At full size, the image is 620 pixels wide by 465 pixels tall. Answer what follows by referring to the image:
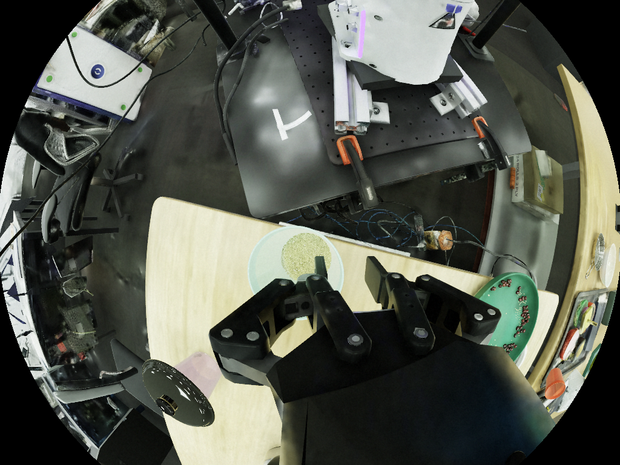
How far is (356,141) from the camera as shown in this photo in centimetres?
27.6

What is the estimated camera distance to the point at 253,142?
310 mm

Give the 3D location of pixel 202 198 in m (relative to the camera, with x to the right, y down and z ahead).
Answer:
(-0.607, -0.193, 1.102)

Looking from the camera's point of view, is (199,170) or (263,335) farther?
(199,170)

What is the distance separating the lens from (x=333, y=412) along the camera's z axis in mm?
32

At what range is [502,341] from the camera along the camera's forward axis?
215mm

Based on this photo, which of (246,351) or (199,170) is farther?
(199,170)

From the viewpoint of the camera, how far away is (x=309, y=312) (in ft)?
0.39

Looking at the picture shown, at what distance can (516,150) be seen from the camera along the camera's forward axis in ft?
0.88

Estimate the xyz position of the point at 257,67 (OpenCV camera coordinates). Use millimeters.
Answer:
(-95, -299, 302)

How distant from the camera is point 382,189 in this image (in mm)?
999

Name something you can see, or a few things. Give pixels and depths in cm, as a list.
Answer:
- mint green cup (259, 258): 18.2 cm
- cardboard box (547, 177): 63.3 cm
- office chair (86, 144): 61.7 cm
- black round disc (191, 403): 16.9 cm

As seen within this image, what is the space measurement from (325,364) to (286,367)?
0.042ft

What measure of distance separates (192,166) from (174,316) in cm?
109.3

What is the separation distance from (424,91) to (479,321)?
357 mm

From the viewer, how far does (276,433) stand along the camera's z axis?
0.27 meters

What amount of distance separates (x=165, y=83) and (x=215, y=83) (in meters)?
1.50

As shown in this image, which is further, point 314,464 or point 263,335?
point 263,335
